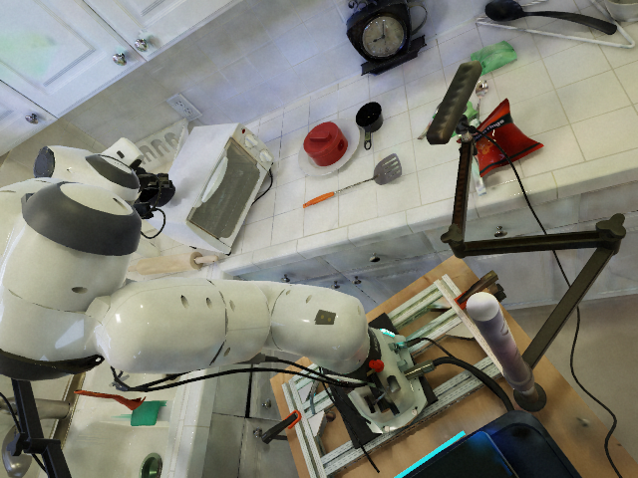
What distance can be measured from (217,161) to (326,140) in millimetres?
315

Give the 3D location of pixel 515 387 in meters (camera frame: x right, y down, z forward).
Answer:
(0.293, 0.222, 0.558)

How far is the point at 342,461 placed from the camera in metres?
0.810

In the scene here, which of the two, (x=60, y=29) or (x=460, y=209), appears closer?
(x=460, y=209)

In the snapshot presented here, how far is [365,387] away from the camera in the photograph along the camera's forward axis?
744 mm

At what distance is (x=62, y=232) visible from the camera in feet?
1.116

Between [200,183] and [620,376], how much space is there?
1.518 m

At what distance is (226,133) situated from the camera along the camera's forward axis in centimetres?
110.9

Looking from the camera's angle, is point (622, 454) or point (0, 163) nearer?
point (622, 454)

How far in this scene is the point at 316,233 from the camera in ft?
3.380

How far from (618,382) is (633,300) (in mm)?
304

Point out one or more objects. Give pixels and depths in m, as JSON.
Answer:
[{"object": "white toaster oven", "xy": [213, 198], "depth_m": 1.071}, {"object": "wooden rolling pin", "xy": [162, 264], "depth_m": 1.230}, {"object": "white plate", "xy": [353, 137], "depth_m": 1.099}, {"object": "black clock", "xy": [385, 34], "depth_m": 1.078}]

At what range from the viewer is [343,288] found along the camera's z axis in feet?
4.243

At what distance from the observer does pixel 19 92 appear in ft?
3.238

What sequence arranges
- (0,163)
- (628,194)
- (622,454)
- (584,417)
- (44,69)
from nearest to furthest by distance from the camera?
1. (622,454)
2. (584,417)
3. (628,194)
4. (44,69)
5. (0,163)

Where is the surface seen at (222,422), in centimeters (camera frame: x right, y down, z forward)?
(-26.8, 51.2, 104.4)

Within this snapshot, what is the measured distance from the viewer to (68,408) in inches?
46.89

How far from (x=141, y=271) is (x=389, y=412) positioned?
37.80 inches
